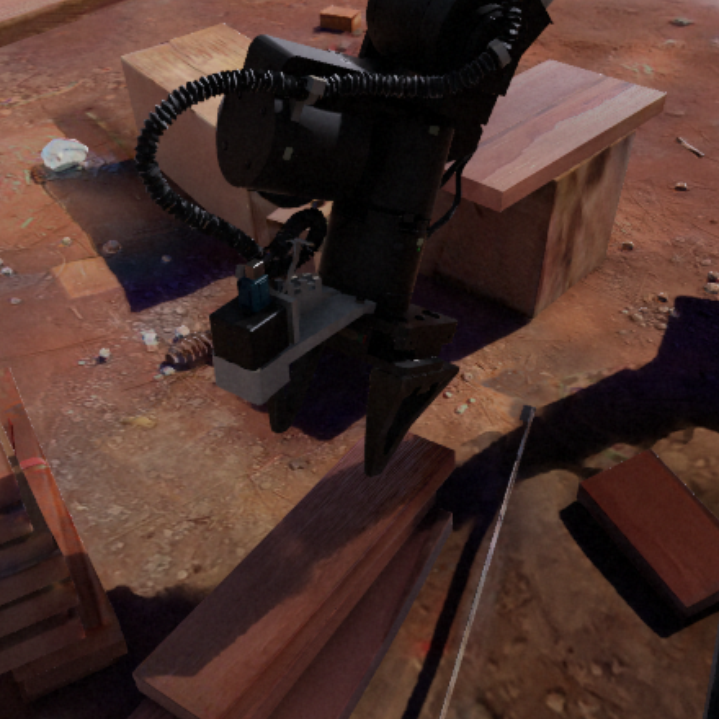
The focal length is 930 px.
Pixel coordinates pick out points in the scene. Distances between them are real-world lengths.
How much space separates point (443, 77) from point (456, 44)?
24 millimetres

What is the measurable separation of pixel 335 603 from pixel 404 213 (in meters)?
0.240

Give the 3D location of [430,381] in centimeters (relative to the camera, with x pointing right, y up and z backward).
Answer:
(4.0, -1.3, -53.0)

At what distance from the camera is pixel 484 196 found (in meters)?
0.740

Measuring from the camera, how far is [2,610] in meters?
0.484

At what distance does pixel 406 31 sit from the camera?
481 mm

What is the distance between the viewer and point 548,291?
2.856 feet

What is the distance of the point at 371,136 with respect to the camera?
0.501m

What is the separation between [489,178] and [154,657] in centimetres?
44.2

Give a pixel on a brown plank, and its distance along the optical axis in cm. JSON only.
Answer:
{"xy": [218, 667], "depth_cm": 51.9}

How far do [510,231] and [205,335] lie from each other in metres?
0.290

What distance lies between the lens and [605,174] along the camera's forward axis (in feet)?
2.801

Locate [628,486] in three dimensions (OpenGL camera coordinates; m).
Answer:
(0.188, -0.089, -0.650)

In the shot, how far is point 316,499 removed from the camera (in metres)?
0.619

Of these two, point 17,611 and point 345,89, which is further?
point 17,611

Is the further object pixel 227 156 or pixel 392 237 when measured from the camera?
pixel 392 237

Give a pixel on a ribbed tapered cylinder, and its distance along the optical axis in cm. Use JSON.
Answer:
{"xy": [193, 345], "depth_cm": 83.0}

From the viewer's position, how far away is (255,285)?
452 millimetres

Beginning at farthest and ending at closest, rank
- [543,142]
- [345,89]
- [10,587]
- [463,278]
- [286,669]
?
[463,278], [543,142], [286,669], [10,587], [345,89]
